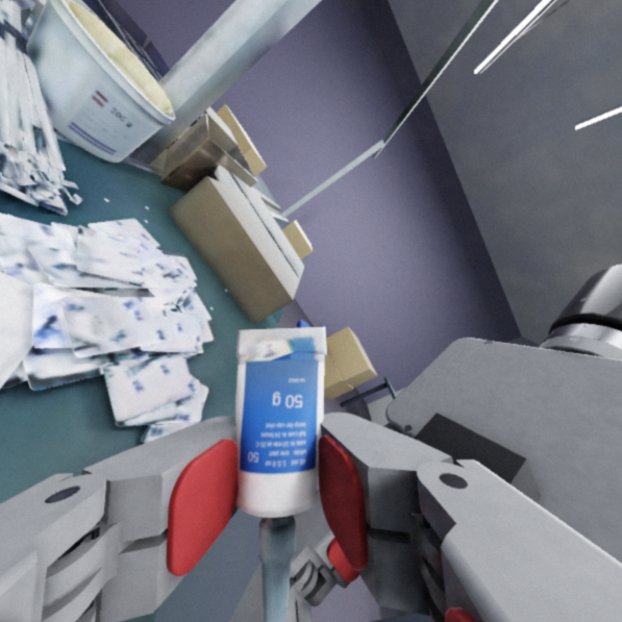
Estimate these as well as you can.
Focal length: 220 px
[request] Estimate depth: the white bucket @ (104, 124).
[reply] 24.1 centimeters
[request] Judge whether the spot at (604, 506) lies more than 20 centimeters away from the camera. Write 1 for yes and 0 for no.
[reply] 0
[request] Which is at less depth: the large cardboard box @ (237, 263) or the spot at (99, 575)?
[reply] The spot at (99, 575)
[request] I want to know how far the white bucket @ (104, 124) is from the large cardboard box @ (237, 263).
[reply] 22.4 centimeters
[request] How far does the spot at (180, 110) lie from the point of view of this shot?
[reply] 31.8 centimeters
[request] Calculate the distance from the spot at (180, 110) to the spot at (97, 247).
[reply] 28.8 centimeters
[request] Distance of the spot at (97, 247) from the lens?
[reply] 18.3 centimeters
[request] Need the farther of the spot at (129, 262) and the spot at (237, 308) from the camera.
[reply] The spot at (237, 308)
